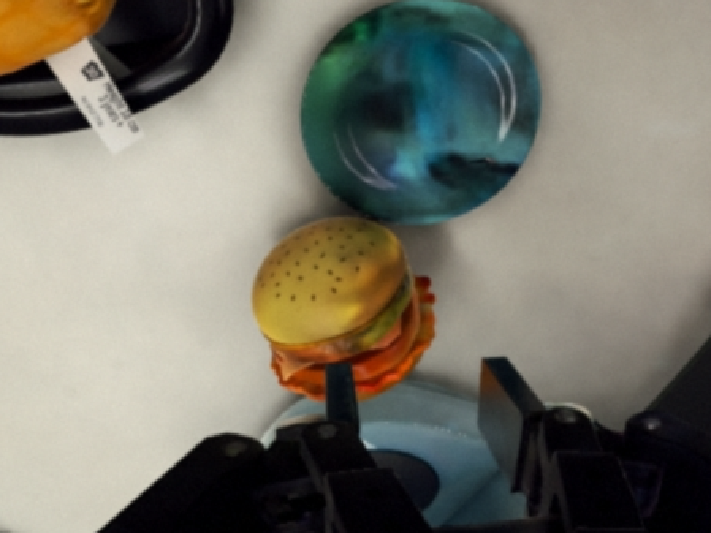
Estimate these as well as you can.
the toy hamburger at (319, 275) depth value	24.0 cm
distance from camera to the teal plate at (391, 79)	25.1 cm
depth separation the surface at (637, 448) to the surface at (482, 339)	22.2 cm
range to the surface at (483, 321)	33.3 cm
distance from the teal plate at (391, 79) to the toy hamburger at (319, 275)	8.6 cm
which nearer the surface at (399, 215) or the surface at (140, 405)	the surface at (399, 215)
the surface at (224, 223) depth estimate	28.6 cm
